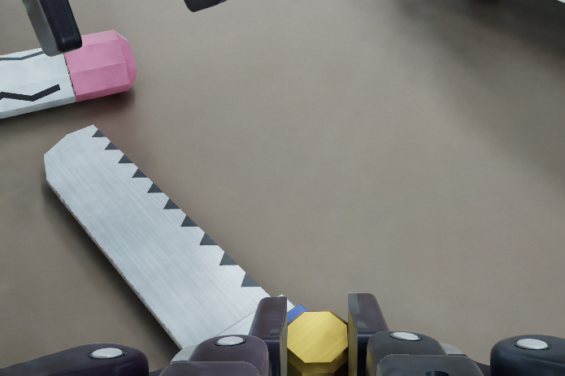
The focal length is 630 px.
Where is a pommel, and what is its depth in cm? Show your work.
Pixel: (112, 72)
Endpoints: (93, 33), (107, 95)
Size in the image = √((107 − 93)² + (95 − 33)²) = 64 px
Physical size ≈ 3.0 cm
Depth = focal length × physical size ÷ size in the image = 630 × 3.0 ÷ 64 = 29.5 cm
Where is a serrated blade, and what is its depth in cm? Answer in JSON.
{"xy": [196, 296], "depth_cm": 19.1}
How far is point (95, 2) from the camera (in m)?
0.391
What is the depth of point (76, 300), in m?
0.206
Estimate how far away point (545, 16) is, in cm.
38.5
